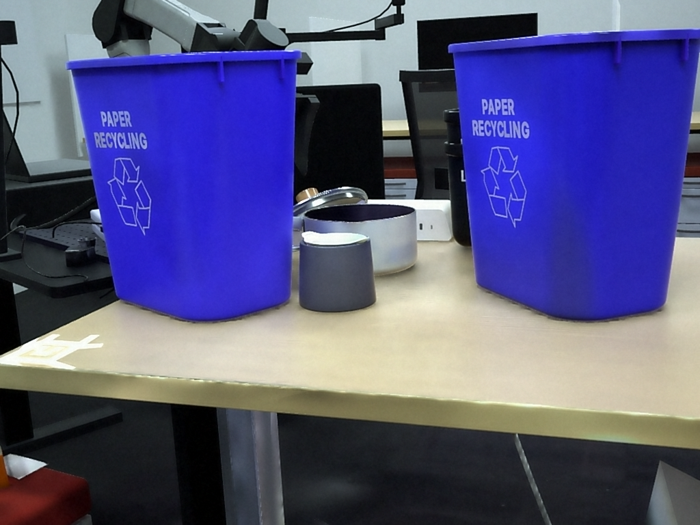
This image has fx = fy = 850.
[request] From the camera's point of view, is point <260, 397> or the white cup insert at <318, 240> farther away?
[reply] The white cup insert at <318, 240>
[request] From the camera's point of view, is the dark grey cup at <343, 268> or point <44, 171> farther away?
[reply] Point <44, 171>
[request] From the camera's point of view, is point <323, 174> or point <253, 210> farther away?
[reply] Point <323, 174>
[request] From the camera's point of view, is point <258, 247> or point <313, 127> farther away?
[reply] Point <313, 127>
